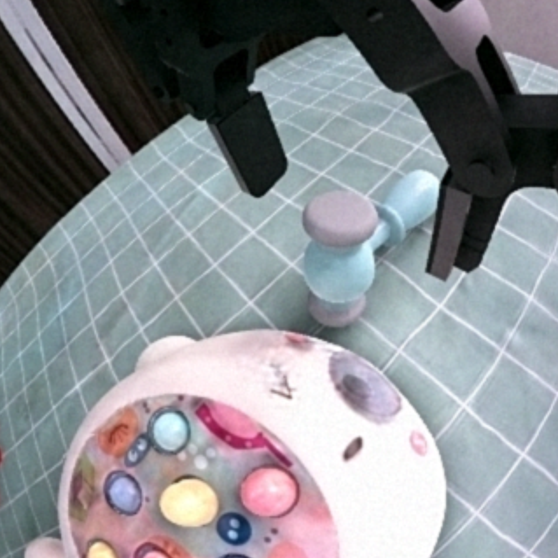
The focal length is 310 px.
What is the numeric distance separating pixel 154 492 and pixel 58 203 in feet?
2.108

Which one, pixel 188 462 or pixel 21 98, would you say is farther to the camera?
pixel 21 98

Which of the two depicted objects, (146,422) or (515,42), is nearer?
(146,422)

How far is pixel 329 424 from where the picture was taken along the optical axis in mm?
116

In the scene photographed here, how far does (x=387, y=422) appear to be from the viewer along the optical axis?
0.120 m

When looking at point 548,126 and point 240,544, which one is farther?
point 240,544

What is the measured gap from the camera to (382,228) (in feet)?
0.545

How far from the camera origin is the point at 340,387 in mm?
132

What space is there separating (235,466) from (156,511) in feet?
0.156

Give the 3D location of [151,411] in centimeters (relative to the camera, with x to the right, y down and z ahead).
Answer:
(-6.2, 6.7, 13.5)

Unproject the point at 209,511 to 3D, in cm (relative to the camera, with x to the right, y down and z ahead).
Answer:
(-2.7, 9.6, 10.0)

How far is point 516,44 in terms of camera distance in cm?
97.9

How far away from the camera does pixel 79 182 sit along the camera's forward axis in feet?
1.785

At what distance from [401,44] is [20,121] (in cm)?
66.8

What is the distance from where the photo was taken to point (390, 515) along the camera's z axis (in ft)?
0.305

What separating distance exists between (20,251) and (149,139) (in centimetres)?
39.4

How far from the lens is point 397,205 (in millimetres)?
171
